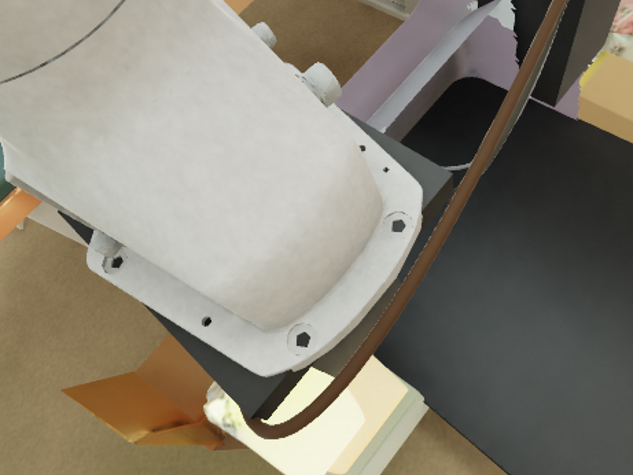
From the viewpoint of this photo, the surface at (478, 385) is 72.6 centimeters away.
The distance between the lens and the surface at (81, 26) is 16.3 centimeters.
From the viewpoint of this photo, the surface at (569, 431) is 66.3 centimeters away.
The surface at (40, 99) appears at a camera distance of 17.5 centimeters.
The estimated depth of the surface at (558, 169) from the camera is 82.9 centimeters.
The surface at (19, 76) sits 16.8 centimeters from the camera.
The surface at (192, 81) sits 19.3 centimeters from the camera.
